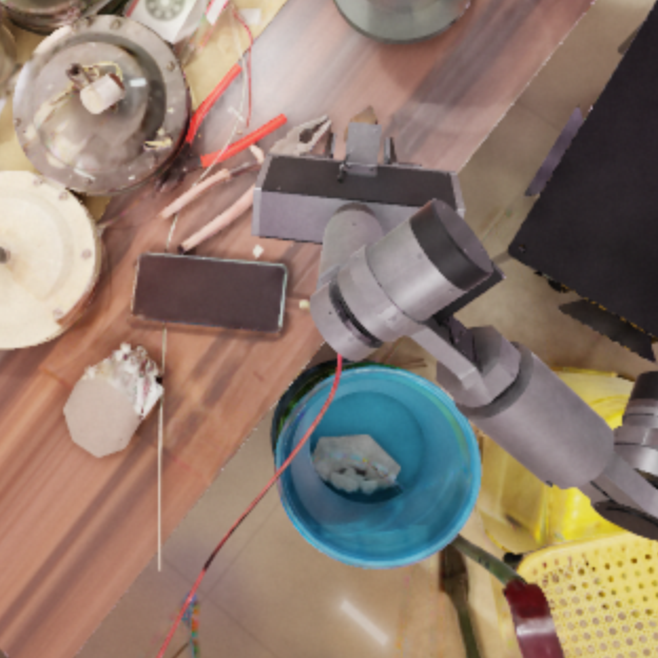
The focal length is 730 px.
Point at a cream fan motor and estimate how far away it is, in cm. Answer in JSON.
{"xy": [15, 230], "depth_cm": 75.9}
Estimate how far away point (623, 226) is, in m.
1.155
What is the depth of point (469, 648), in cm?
141.6
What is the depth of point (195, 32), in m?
0.813
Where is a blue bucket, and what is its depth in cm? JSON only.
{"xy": [382, 412], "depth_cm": 118.9}
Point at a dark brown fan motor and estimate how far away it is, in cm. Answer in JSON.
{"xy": [138, 110], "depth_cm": 74.0}
